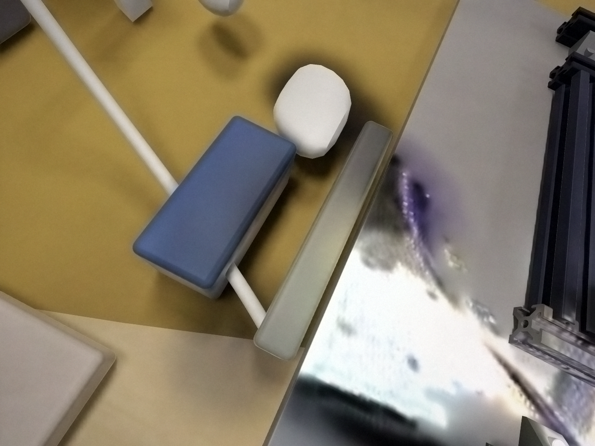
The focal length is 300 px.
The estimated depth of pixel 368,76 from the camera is 250mm.
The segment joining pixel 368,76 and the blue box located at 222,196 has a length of 181mm.
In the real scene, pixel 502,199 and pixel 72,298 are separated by 272mm, point to point.
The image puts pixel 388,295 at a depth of 170mm.
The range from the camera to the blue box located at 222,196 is 142mm.
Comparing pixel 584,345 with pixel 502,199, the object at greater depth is pixel 502,199.
